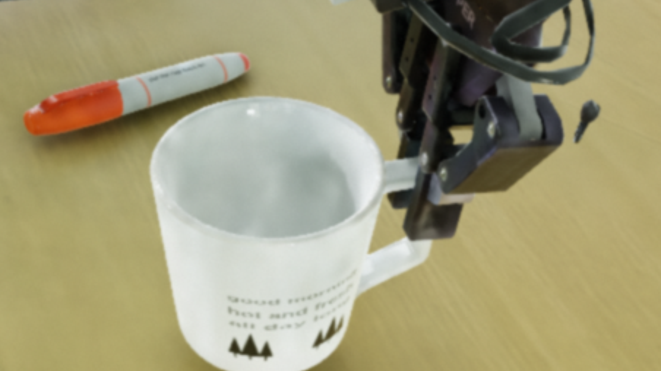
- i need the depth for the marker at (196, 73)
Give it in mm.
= 826
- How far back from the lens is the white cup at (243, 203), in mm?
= 670
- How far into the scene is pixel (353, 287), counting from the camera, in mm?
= 628
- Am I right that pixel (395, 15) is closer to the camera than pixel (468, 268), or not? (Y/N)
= Y.
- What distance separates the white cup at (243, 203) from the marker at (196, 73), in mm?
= 175
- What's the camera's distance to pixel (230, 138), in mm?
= 649
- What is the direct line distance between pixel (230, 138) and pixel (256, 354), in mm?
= 94
